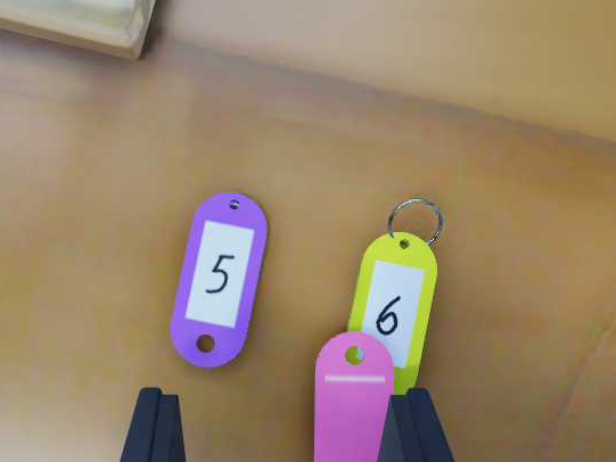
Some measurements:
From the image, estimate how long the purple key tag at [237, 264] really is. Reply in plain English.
The overall length of the purple key tag at [237, 264] works out to 49 millimetres.
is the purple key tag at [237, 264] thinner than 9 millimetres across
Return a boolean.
False
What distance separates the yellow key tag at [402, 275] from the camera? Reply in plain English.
In this image, the depth of the yellow key tag at [402, 275] is roughly 176 millimetres.
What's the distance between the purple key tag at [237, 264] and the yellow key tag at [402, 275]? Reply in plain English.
The distance from the purple key tag at [237, 264] to the yellow key tag at [402, 275] is 46 millimetres.
